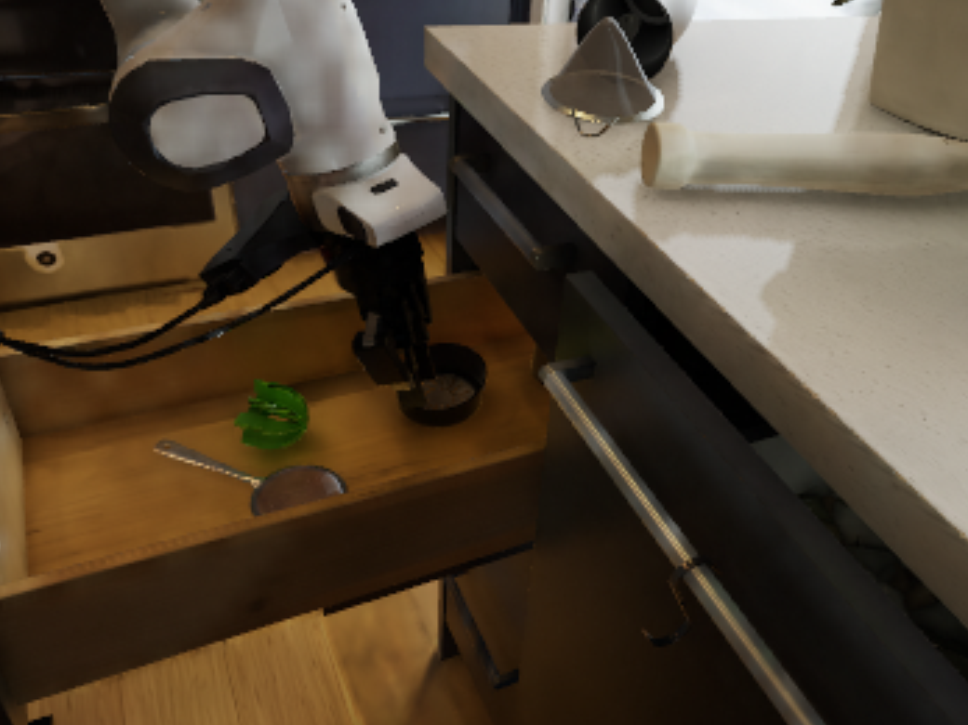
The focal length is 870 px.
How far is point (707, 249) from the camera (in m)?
0.505
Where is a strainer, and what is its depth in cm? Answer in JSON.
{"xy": [271, 494], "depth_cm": 70.3}
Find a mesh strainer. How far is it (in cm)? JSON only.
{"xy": [601, 68], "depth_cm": 63.3}
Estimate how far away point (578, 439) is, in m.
0.571
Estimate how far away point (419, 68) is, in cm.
195.0
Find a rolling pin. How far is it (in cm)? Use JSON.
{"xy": [788, 157], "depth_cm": 55.7}
